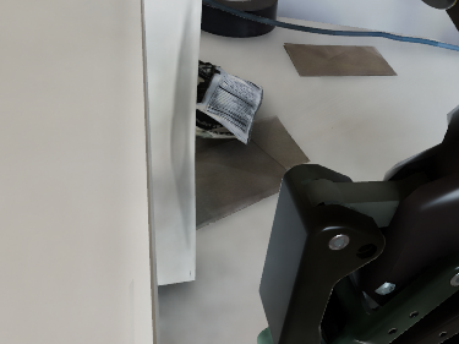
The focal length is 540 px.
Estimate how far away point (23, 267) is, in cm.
9.8
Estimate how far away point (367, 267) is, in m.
0.165
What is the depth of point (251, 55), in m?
0.859
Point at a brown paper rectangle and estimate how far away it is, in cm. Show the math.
Pixel: (310, 56)
Edges: (290, 59), (387, 62)
Apparent span = sqrt((387 - 290)^2 + (62 - 59)^2) = 97 px
Physical span ≈ 16.7 cm
Depth = focal length * physical span / apparent span = 540 * 16.7 / 97 = 93.0 cm
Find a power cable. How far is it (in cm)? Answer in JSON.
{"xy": [266, 21], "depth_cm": 86.1}
